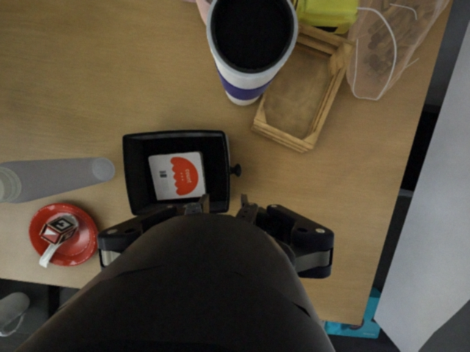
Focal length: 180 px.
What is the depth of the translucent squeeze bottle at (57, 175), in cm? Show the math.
Real span ≈ 14.1 cm
Opposite edges: (20, 181), (114, 167)
Span in the image = √((114 - 20)² + (181 - 167)²) = 95 px
Depth = focal length × real span / span in the image = 180 × 14.1 / 95 = 26.7 cm
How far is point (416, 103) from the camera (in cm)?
33.5
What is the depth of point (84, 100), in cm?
33.2
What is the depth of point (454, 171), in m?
0.33
